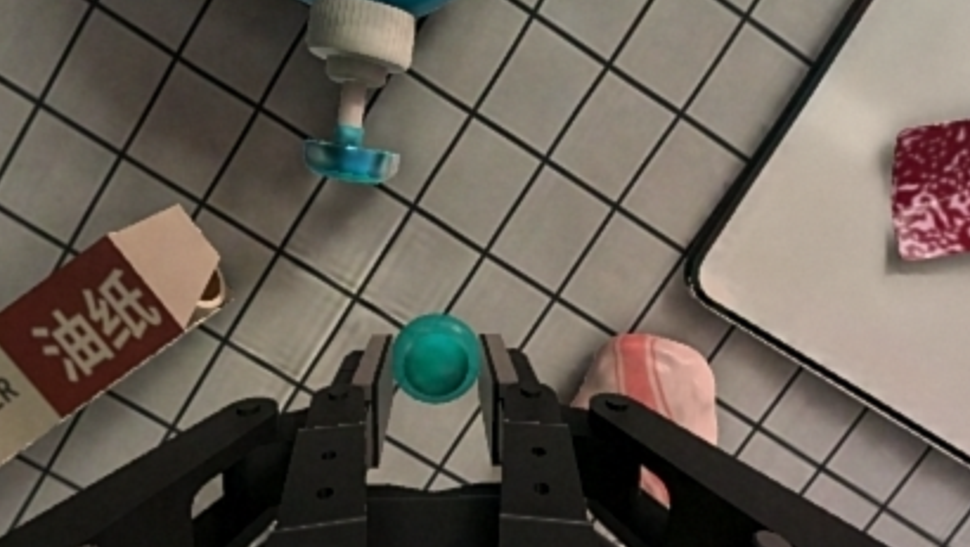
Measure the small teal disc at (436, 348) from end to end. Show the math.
True size ≈ 2.9 cm
Edge pixels: (436, 313), (436, 404)
Size in pixels = 404 - 313 = 91 px
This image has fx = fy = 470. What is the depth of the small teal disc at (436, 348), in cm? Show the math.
Depth = focal length * true size / size in pixels = 470 * 2.9 / 91 = 15.0 cm
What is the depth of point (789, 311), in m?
0.205
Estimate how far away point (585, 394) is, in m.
0.197
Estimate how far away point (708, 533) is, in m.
0.078
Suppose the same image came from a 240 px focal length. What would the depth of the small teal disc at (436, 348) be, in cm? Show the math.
Depth = focal length * true size / size in pixels = 240 * 2.9 / 91 = 7.6 cm
